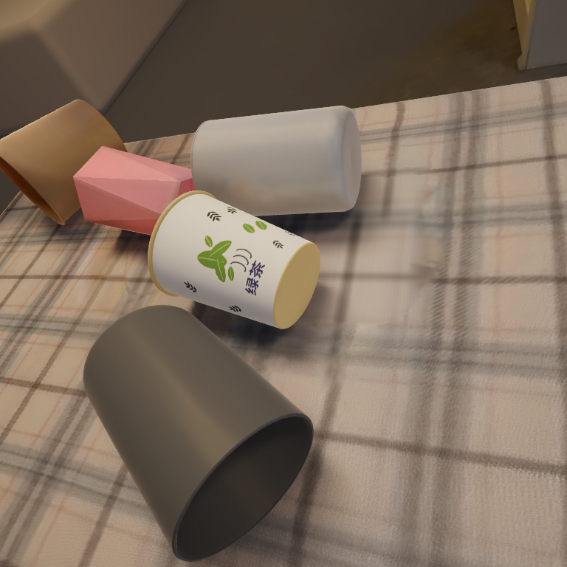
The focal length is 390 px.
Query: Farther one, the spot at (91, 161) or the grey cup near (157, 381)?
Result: The spot at (91, 161).
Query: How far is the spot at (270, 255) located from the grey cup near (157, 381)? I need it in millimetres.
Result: About 84 mm.
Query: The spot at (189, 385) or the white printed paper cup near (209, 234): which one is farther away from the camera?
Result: The white printed paper cup near (209, 234).
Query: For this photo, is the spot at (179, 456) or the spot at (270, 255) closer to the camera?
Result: The spot at (179, 456).
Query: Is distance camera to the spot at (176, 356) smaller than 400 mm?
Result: Yep.
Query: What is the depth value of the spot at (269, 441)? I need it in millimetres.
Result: About 202 mm.
